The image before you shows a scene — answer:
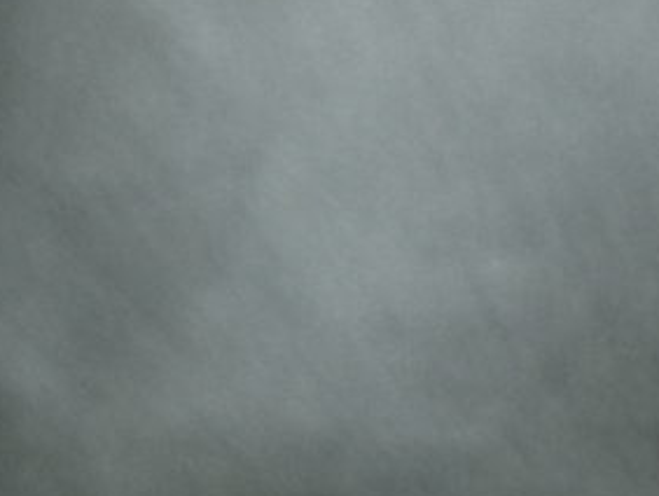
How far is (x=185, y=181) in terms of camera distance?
0.077m

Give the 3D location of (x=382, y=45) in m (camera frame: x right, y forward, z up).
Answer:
(0.006, 0.066, 0.020)

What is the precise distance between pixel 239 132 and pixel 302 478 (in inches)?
2.06

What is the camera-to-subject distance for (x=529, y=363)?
3.23 inches

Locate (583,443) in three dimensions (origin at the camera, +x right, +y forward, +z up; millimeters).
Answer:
(36, 87, -28)

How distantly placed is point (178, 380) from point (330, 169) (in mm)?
37

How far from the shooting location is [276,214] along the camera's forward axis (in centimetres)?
7.7

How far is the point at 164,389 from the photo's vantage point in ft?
0.306

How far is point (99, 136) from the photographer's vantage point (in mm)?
76

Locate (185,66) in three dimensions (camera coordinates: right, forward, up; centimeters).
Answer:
(-1.3, 7.1, 1.8)

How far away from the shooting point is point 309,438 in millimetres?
94

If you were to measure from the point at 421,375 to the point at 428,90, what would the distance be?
0.124 feet

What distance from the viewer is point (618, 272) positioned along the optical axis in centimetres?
7.3

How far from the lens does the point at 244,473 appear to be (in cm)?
10.0

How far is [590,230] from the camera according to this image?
7.1 cm
